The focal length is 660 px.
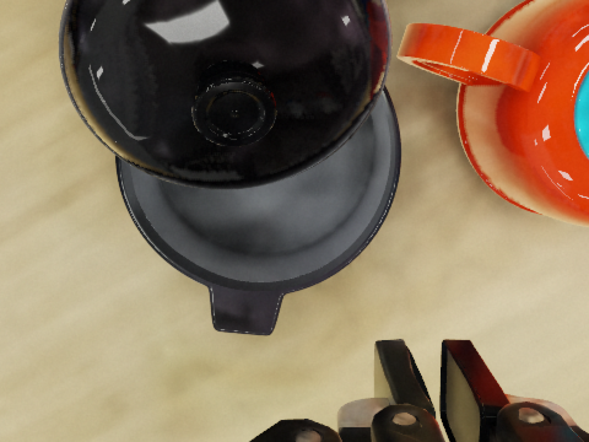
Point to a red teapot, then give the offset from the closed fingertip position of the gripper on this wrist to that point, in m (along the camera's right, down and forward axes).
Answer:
(513,158), offset (0.058, -0.063, 0.105)

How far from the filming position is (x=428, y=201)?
34.3 centimetres

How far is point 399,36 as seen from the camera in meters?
0.327

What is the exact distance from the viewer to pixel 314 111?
0.261 meters

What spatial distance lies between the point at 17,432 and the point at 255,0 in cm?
28.2

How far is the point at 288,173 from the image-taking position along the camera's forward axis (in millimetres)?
285

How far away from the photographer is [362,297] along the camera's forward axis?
353mm

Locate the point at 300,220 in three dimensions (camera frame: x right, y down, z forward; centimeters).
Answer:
(0.3, 0.0, 34.2)

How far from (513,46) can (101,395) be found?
0.276 metres

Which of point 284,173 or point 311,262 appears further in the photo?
point 311,262

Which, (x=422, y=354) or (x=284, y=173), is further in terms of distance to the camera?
(x=422, y=354)

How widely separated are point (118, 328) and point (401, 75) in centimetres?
20.1

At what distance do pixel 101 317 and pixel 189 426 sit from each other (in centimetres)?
7.9

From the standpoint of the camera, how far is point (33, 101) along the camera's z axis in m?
0.334

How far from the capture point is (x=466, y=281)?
0.351 m

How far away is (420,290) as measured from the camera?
1.156ft

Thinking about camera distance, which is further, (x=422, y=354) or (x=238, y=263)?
(x=422, y=354)

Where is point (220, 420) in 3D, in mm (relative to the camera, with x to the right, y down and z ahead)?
(-42, 111, 368)
